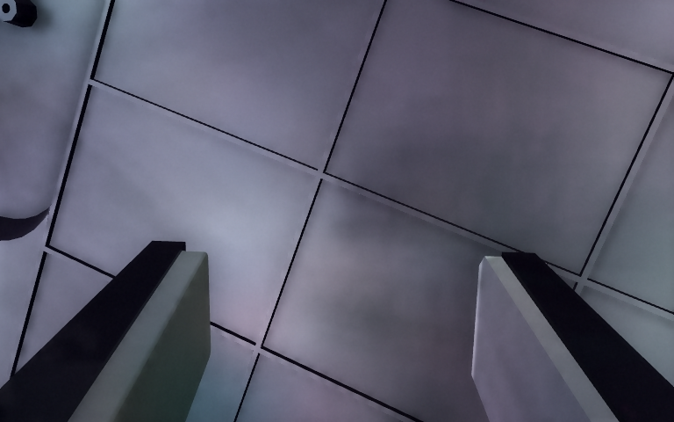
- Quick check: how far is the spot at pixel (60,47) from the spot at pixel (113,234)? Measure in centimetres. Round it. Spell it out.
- Four centimetres.
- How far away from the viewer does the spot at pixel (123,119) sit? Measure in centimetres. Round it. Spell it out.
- Twelve centimetres.
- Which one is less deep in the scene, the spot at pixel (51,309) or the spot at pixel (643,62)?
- The spot at pixel (643,62).
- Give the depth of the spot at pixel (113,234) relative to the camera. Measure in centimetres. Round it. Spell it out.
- Twelve centimetres.
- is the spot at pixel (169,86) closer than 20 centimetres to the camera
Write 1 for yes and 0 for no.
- 1
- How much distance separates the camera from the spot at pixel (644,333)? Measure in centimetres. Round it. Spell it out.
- Ten centimetres.
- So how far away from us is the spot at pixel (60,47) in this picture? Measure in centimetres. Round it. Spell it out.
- Thirteen centimetres.
